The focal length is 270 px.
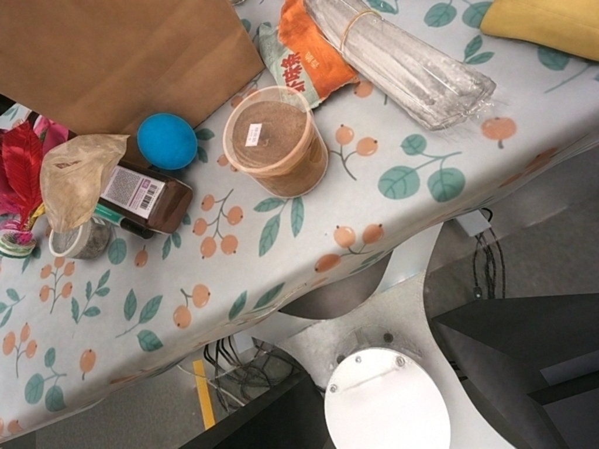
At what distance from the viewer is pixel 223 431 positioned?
0.437 meters

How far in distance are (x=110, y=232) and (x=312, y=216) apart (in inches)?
10.91

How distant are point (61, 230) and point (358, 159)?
28.5 centimetres

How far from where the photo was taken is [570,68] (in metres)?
0.219

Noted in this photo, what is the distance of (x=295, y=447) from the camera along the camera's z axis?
1.693 ft

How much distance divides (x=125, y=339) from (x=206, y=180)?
0.198 m

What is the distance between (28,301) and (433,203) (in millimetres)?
517

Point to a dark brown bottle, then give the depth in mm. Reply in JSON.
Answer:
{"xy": [143, 187], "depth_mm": 292}

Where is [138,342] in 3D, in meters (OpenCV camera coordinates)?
(-0.172, 0.127, 0.289)

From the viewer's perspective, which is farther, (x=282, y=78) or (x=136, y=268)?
(x=136, y=268)

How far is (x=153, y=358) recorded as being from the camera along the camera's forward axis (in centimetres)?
28.3

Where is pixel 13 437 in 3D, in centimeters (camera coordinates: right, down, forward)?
(-37.0, 27.5, 34.8)

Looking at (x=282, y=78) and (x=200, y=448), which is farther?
(x=200, y=448)

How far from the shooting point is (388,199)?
0.238 metres

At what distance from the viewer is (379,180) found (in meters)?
0.246

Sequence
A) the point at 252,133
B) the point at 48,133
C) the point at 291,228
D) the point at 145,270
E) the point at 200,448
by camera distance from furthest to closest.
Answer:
the point at 48,133 → the point at 200,448 → the point at 145,270 → the point at 291,228 → the point at 252,133

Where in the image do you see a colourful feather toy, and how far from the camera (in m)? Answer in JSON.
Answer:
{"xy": [19, 152], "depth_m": 0.324}

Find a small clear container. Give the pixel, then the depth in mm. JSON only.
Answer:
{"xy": [97, 228], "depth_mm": 339}

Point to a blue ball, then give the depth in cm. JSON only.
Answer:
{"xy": [156, 139], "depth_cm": 28.2}

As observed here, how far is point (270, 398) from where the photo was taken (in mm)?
582

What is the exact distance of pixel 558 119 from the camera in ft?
0.694
